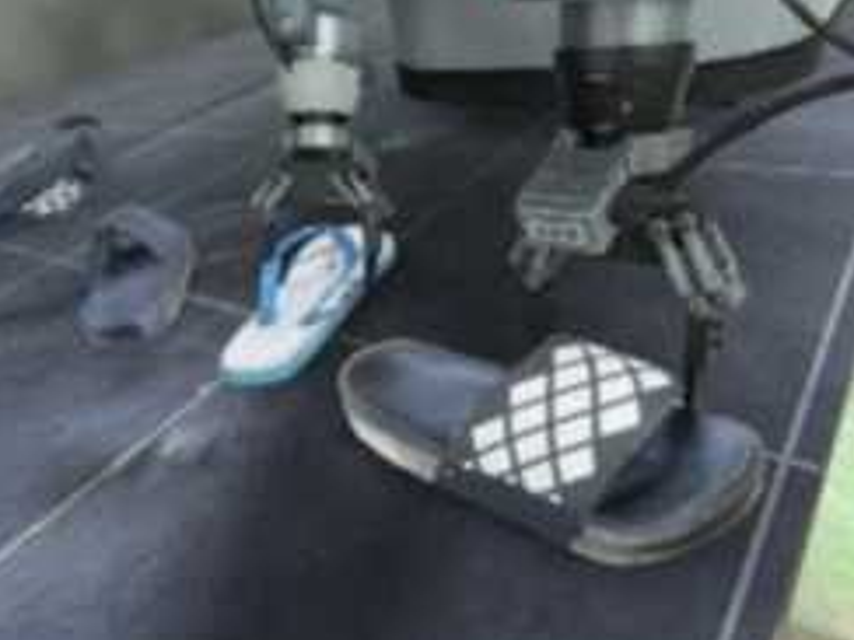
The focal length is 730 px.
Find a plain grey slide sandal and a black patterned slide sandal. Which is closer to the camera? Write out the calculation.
Plain grey slide sandal: pixel (120, 278), depth ≈ 78.2 cm
Black patterned slide sandal: pixel (547, 463), depth ≈ 39.1 cm
Comparison: 39.1 < 78.2
Closer to the camera: black patterned slide sandal
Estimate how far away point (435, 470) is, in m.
0.434
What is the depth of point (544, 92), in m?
0.903
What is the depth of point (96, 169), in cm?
114.6
